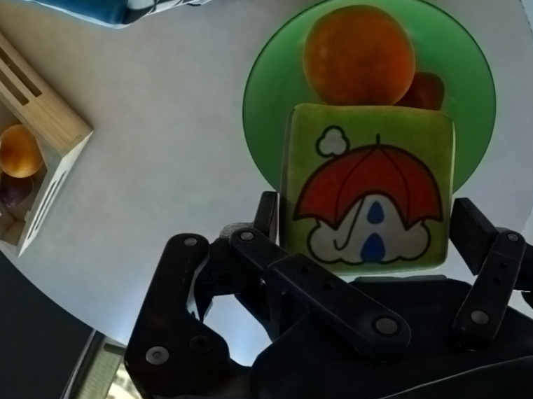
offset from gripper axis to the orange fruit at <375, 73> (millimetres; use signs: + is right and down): (+5, -63)
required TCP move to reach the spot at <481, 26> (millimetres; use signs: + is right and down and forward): (+108, -103, +97)
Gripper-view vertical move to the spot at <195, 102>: up
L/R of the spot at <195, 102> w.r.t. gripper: left
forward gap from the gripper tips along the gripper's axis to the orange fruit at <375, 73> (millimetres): 26
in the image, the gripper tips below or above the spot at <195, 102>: below
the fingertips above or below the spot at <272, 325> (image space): above
